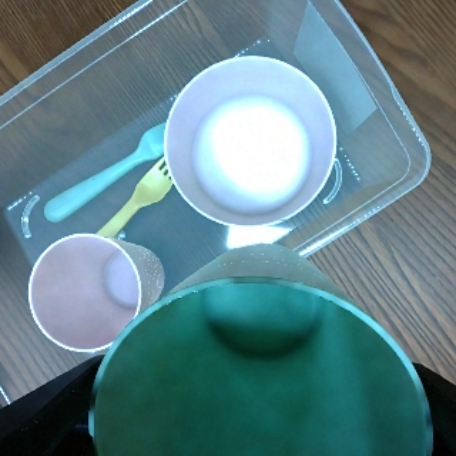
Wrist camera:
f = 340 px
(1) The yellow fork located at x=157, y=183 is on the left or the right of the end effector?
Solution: Left.
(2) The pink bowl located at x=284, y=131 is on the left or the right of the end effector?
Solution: Right.
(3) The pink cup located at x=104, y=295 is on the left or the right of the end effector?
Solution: Left.
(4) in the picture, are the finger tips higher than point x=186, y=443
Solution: Yes.
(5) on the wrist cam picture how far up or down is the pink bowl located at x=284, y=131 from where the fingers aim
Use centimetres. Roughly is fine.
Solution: Up by 5 centimeters.
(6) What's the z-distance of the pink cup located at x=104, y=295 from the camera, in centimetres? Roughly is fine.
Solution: 30 centimeters.
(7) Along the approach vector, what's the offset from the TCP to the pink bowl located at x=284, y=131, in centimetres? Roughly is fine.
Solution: 22 centimeters.
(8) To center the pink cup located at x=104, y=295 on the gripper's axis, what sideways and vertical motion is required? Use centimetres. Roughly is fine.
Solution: Left by 13 centimeters and down by 8 centimeters.
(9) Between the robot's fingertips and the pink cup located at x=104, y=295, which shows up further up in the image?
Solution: The pink cup located at x=104, y=295.
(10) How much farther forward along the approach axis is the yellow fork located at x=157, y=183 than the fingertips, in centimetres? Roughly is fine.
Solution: 22 centimeters.
